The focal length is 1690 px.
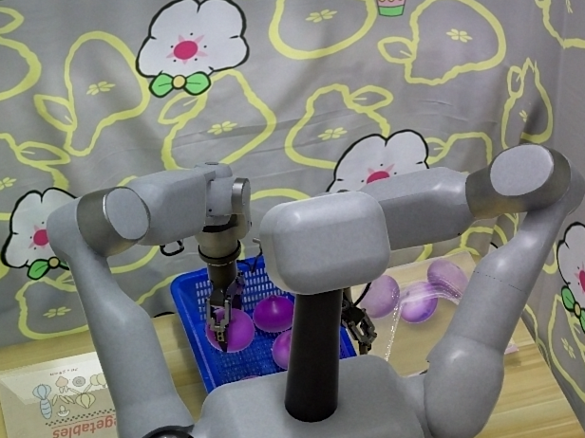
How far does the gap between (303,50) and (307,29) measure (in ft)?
0.133

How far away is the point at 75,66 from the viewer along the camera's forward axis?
2.683 meters

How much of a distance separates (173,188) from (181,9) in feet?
1.174

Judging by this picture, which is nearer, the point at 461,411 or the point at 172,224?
the point at 461,411

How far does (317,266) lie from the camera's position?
2.110 metres

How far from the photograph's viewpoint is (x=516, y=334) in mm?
3048

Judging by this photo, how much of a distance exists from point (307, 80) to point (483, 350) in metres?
0.696

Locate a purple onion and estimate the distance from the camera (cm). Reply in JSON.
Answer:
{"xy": [282, 314], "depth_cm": 300.9}

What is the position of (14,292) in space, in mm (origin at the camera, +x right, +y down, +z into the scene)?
(-486, 129, 2945)

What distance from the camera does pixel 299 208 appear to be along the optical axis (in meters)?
2.121

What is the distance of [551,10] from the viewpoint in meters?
2.672

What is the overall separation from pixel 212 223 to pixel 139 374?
418 millimetres

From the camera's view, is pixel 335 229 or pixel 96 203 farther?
pixel 96 203

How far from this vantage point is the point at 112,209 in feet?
7.575

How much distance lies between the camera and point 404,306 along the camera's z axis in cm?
304.6

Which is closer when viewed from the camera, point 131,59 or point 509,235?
point 131,59

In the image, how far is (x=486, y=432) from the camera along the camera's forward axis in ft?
9.421

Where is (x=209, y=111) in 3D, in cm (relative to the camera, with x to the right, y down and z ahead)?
(-14.0, -18.2, 284.5)
